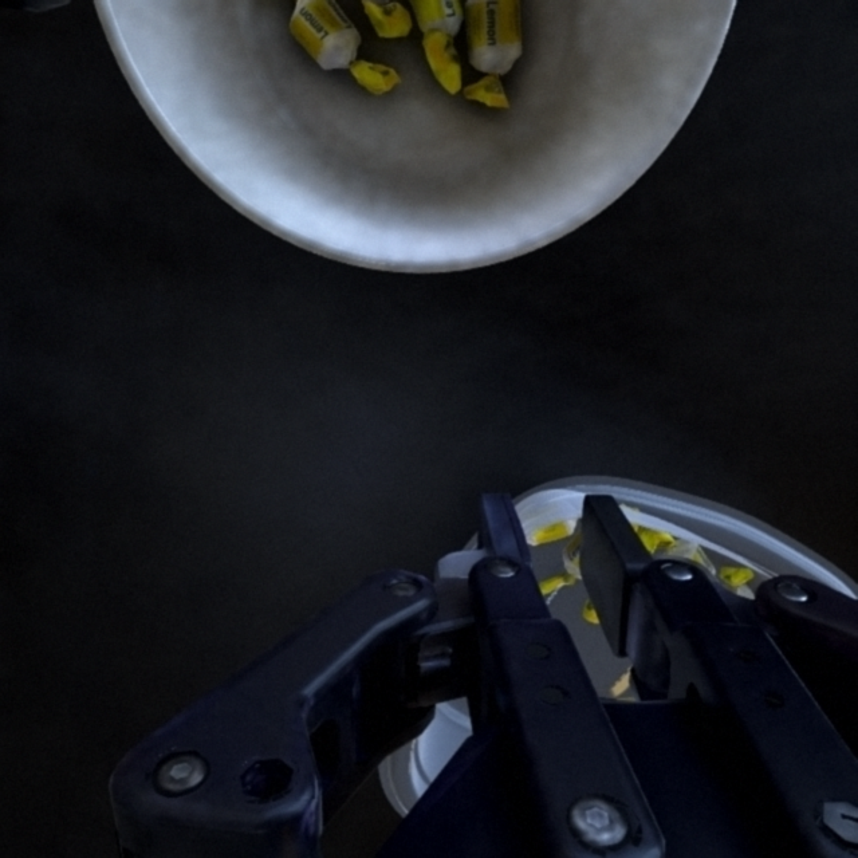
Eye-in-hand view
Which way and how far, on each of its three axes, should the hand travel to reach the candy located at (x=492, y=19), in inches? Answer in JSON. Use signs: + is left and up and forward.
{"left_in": 0.3, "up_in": 5.4, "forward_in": 3.7}

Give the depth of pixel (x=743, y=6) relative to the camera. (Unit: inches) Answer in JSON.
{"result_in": 9.3}

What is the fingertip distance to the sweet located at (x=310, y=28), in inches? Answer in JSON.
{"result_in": 6.8}

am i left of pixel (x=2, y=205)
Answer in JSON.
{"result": false}

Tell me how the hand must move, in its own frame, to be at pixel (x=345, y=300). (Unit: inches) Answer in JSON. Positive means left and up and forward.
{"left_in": 2.4, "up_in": 1.7, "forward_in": 4.4}

